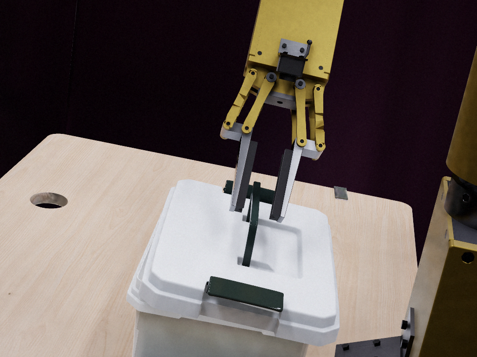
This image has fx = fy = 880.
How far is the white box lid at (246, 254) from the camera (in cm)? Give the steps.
Real size ~ 17.6 cm
Edges: (155, 233), (335, 275)
Size in the image = sqrt((335 - 155)**2 + (275 - 233)**2) = 185 px
Depth = focal length * real size / size in the image = 880 * 17.6 / 185 = 83.7 cm
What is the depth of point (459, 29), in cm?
220.1
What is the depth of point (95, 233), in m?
1.153
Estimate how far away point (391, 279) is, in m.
1.163
